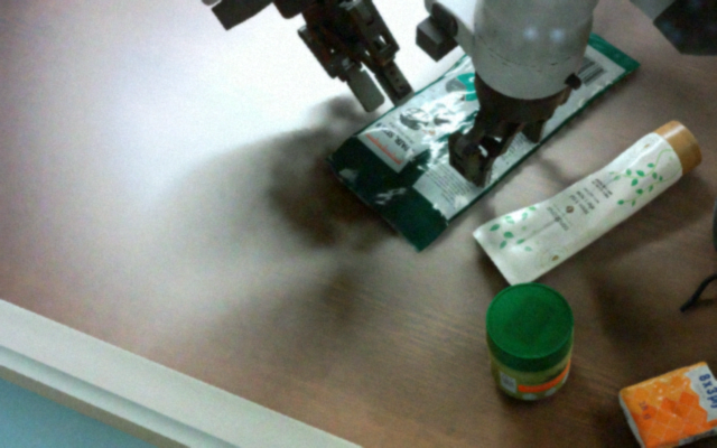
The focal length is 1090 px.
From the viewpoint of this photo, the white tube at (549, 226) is 95.3 centimeters away.
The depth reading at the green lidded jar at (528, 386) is 86.3 centimeters.
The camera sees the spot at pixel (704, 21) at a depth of 72.3 centimeters.
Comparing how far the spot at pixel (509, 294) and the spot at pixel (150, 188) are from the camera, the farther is the spot at pixel (150, 188).
